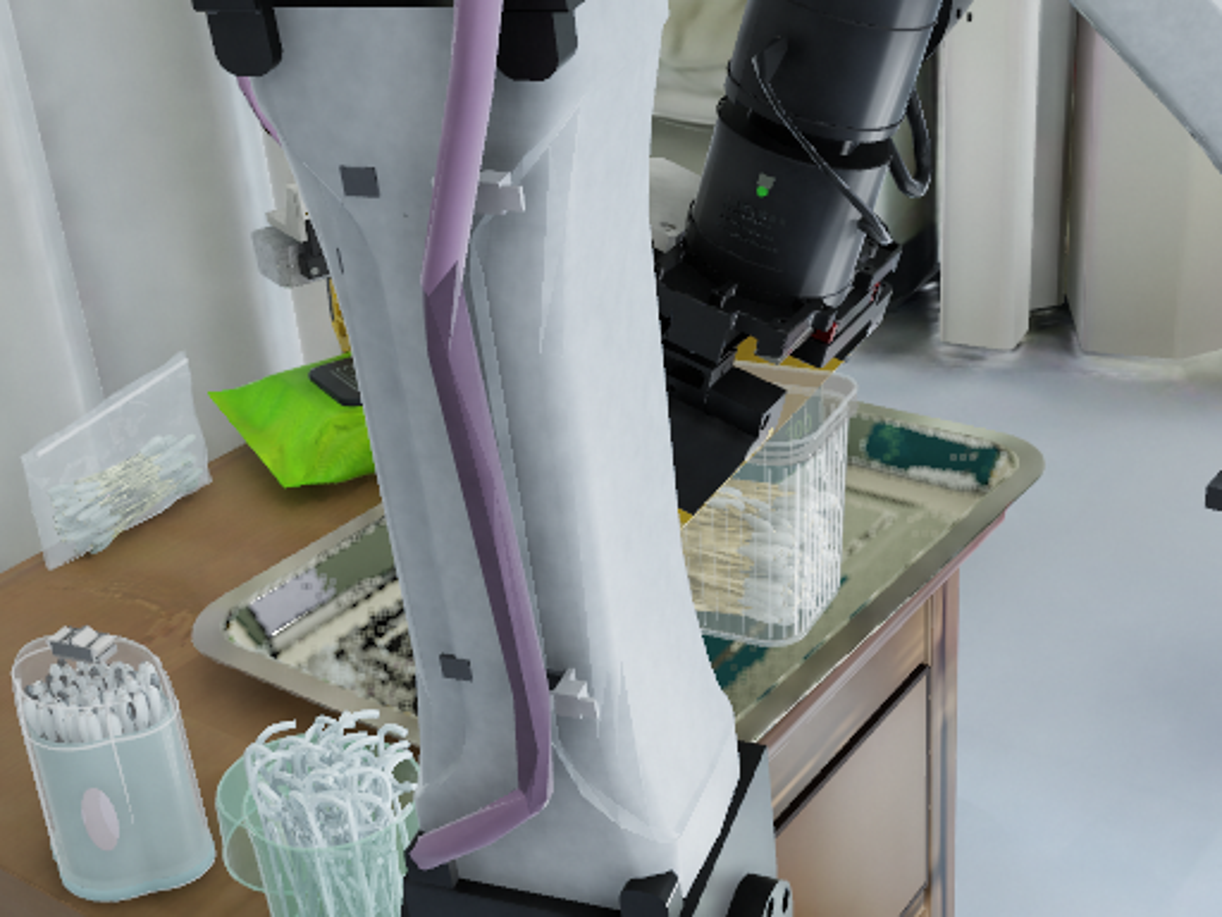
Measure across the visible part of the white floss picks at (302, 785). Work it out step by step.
Real size ≈ 4.7 cm
Edge pixels: (253, 793), (391, 771)
Apparent size = √((391 − 253)² + (793 − 771)²) = 140 px
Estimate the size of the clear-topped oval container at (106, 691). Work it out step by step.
Real size ≈ 9.8 cm
Edge pixels: (78, 628), (141, 883)
Apparent size = √((141 − 78)² + (883 − 628)²) = 263 px
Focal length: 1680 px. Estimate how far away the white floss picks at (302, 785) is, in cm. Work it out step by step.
Distance from the camera = focal length × real size / apparent size = 1680 × 4.7 / 140 = 56.4 cm
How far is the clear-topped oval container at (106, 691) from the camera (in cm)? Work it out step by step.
Distance from the camera = focal length × real size / apparent size = 1680 × 9.8 / 263 = 62.6 cm
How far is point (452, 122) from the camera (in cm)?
24.9
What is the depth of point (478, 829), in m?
0.34
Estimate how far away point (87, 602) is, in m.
0.82
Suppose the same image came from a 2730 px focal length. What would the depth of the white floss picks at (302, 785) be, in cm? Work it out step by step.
Distance from the camera = focal length × real size / apparent size = 2730 × 4.7 / 140 = 91.7 cm
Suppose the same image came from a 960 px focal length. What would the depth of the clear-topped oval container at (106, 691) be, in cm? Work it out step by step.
Distance from the camera = focal length × real size / apparent size = 960 × 9.8 / 263 = 35.8 cm
